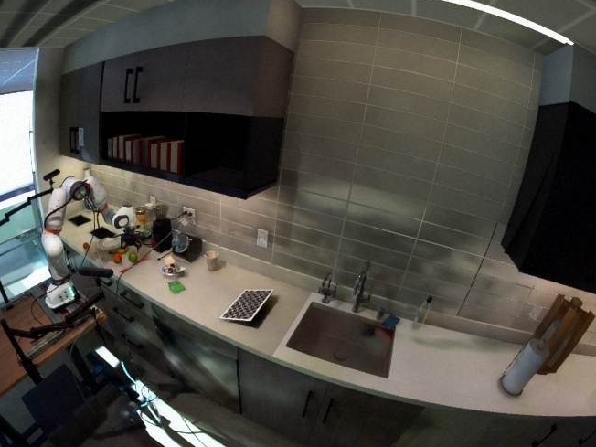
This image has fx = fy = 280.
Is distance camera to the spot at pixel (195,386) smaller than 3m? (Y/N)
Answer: Y
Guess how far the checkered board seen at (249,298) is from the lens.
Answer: 1.5m
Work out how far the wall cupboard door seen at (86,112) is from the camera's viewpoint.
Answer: 1.6m
